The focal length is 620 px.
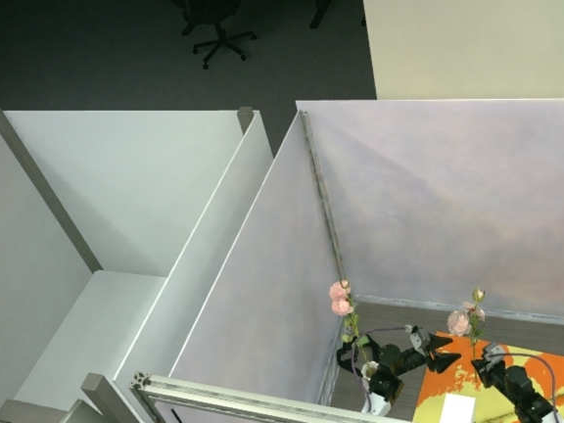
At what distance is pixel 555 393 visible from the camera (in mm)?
2112

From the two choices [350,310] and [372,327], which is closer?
[350,310]

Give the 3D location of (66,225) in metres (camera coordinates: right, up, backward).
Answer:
(-0.984, -0.065, -2.839)

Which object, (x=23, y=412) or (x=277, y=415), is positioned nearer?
(x=277, y=415)

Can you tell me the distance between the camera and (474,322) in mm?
1747

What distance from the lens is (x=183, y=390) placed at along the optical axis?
4.195ft

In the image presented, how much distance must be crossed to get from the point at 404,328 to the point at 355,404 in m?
0.620

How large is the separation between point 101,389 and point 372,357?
4.067 ft

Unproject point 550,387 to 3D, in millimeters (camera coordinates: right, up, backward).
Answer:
(917, -600, -2130)

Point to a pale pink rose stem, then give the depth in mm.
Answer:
(456, 325), 1673 mm

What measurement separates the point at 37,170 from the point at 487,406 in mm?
1998

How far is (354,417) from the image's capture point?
1.141 m

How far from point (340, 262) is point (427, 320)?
1.331ft

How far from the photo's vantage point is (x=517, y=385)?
65.62 inches

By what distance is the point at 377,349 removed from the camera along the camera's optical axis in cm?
237.9

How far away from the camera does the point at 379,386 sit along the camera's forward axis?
5.797ft

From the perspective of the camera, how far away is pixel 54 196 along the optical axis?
2.748m

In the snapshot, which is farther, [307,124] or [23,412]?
[23,412]
